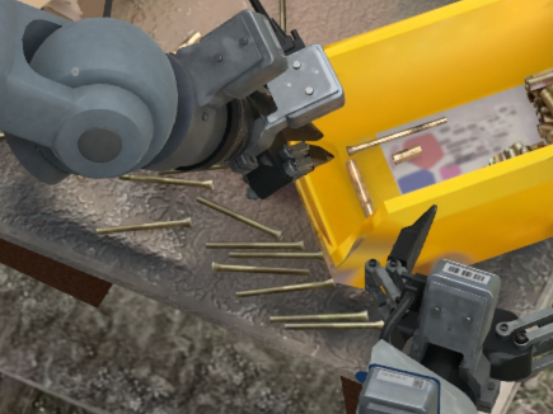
viewer distance to the brass sleeve seen at <548, 95> = 2.08 m
depth of the screw seen at <167, 225> = 2.07 m
depth to the surface at <511, 9> = 2.03 m
the surface at <448, 172> depth from viewpoint = 2.08 m
the surface at <448, 172> → the brass sleeve seen at <548, 95> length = 0.09 m
camera-to-surface at <70, 290> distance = 2.30 m
